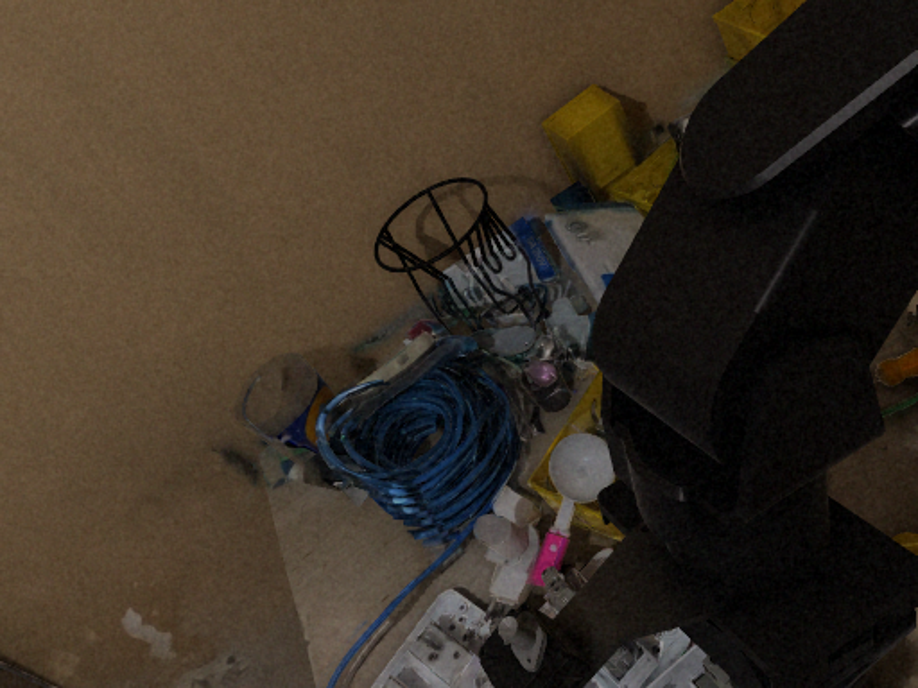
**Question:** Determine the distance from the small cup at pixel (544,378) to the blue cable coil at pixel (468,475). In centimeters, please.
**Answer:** 10 cm

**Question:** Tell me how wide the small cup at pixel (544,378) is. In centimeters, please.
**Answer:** 3 cm

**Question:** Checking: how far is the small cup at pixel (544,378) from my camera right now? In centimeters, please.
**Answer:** 61 cm

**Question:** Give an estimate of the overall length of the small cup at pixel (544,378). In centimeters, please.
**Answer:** 4 cm

